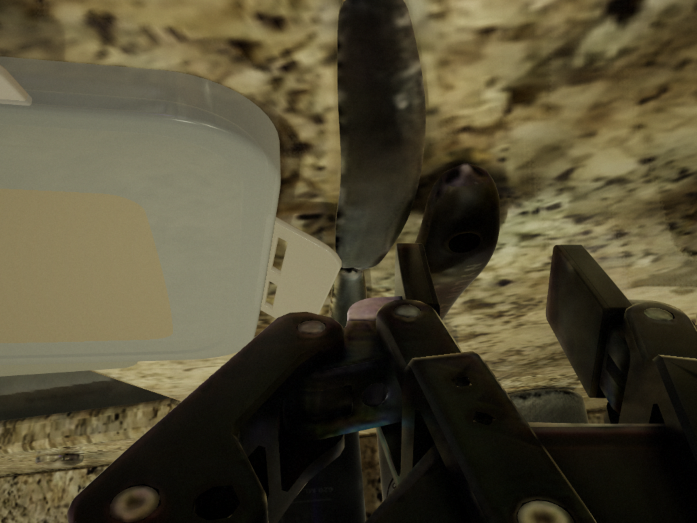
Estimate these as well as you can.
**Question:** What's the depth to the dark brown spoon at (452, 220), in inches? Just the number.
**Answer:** 6.4

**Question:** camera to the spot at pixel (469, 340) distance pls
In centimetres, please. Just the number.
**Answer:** 32.0

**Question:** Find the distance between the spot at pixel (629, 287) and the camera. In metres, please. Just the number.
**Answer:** 0.261

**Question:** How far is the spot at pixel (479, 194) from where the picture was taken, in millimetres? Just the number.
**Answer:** 157

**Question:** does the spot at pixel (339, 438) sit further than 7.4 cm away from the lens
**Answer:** Yes

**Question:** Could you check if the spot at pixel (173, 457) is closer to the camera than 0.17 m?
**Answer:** Yes

